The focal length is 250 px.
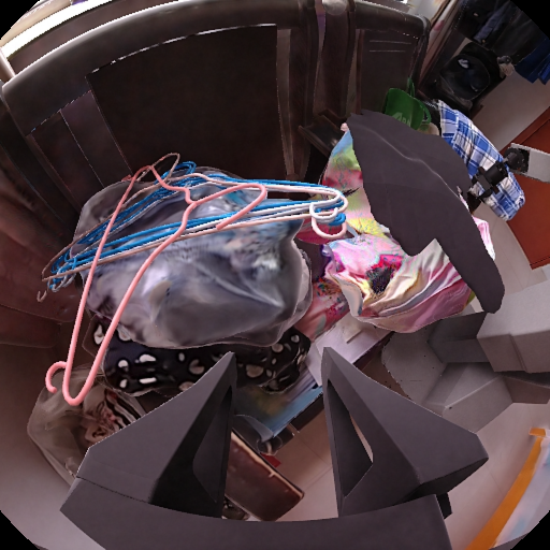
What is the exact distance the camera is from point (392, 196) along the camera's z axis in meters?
0.390

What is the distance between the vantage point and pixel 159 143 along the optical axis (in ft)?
1.201

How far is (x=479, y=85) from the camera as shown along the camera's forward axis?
28.19 inches

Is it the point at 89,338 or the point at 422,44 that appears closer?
the point at 89,338

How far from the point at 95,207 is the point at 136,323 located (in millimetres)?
202

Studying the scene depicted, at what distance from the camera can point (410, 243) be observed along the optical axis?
38.0cm

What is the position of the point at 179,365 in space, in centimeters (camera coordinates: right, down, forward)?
(-12.7, 12.2, 30.3)

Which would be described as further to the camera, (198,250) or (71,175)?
(71,175)

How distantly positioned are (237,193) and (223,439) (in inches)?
11.86

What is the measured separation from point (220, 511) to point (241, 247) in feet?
0.815

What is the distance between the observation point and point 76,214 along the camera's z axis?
318 millimetres

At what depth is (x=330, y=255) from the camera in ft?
1.752

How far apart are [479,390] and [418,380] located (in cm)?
22.5

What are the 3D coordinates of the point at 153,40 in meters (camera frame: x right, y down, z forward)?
(-0.180, -0.347, 0.219)

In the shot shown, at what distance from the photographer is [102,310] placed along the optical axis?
27.4 centimetres

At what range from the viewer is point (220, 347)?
359mm
